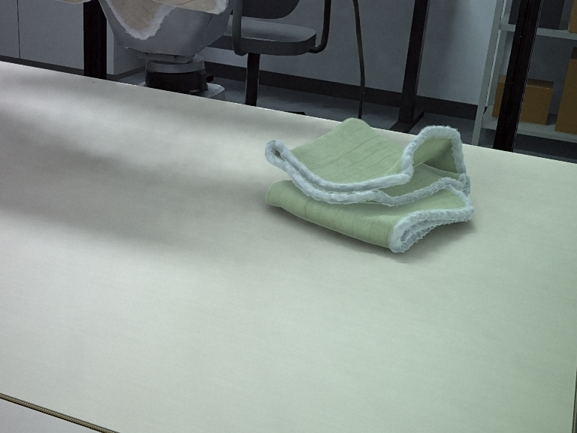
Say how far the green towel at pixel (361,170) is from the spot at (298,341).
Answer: approximately 0.250 m
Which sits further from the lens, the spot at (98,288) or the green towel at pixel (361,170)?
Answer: the green towel at pixel (361,170)
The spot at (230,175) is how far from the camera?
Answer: approximately 0.734 m
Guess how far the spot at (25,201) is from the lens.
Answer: approximately 0.635 m
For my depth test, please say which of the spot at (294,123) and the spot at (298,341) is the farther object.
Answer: the spot at (294,123)
